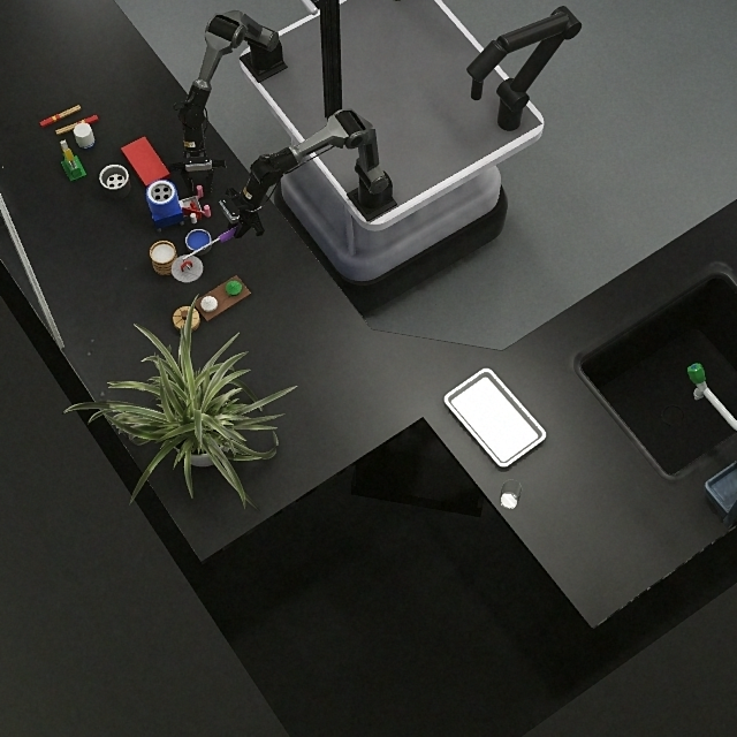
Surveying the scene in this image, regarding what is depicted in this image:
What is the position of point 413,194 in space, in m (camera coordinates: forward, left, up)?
(4.281, -0.133, 0.511)

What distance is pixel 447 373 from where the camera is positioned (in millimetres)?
4022

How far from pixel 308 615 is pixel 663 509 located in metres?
1.247

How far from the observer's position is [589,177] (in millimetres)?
5230

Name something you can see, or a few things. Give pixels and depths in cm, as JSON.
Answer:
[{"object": "red rectangular block", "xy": [151, 166], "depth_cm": 429.4}, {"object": "stove", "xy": [162, 217], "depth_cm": 416.8}, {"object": "green potted plant", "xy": [187, 402], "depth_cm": 377.1}, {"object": "tray", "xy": [504, 445], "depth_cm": 392.6}]

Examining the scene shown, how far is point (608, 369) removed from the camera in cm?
427.5

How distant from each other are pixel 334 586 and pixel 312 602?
85 mm

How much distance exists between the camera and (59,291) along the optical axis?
13.573 ft

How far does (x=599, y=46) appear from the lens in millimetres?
5484

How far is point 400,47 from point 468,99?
283 millimetres

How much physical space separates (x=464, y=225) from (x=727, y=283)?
1.031 meters

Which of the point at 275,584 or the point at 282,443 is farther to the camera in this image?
the point at 275,584

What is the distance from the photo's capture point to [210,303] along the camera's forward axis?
4.081 metres

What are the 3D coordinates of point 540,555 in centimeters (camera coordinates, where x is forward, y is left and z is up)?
(379.3, -44.7, -48.5)

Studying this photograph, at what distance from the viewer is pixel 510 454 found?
12.844 feet

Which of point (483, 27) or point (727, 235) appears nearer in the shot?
point (727, 235)

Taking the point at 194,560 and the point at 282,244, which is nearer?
the point at 282,244

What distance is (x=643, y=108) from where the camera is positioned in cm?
536.0
